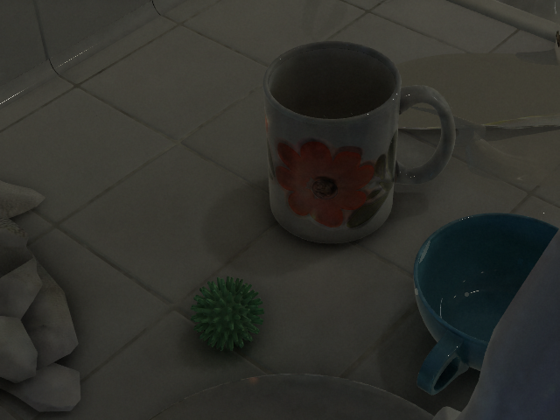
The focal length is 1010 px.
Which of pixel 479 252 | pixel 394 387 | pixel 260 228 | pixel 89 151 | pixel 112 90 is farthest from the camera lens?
pixel 112 90

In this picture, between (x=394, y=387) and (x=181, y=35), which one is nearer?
(x=394, y=387)

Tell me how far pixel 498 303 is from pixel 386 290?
0.07 m

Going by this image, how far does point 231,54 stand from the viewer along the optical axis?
2.633ft

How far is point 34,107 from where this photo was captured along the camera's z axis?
0.76 meters

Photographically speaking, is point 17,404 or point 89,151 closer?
point 17,404

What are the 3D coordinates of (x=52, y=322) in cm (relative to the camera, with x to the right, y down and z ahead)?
(-13.3, 6.6, 58.6)

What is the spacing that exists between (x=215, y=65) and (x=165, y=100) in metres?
0.06

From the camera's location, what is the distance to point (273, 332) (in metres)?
0.59

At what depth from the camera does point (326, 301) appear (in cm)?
60.6

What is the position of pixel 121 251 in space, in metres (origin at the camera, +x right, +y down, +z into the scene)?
(-0.102, 0.027, 0.643)

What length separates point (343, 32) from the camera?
2.691 feet

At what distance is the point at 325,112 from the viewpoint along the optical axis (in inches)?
26.22

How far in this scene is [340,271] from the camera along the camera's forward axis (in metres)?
0.62

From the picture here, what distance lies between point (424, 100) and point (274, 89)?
93 mm

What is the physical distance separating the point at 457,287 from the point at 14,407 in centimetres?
26.2

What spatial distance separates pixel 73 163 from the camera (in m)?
0.71
